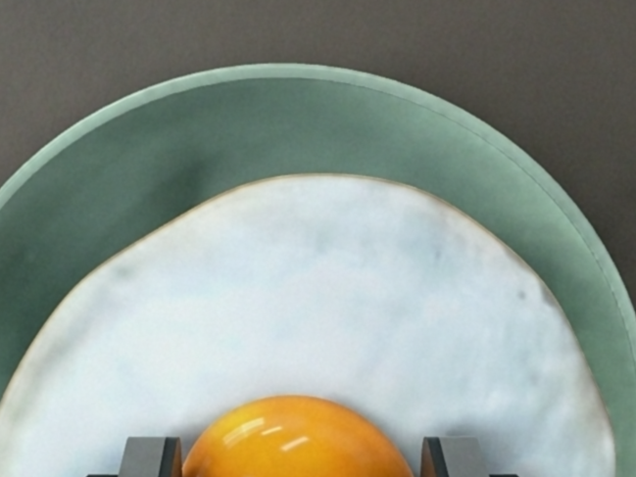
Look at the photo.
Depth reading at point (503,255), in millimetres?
~163 mm
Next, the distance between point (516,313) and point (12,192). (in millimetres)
~80 mm
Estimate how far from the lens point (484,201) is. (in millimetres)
~208 mm
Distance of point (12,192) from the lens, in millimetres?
~180 mm
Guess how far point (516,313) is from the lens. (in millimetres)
~162 mm
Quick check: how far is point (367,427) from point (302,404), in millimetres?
~10 mm
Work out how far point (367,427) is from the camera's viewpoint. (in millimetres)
~159 mm
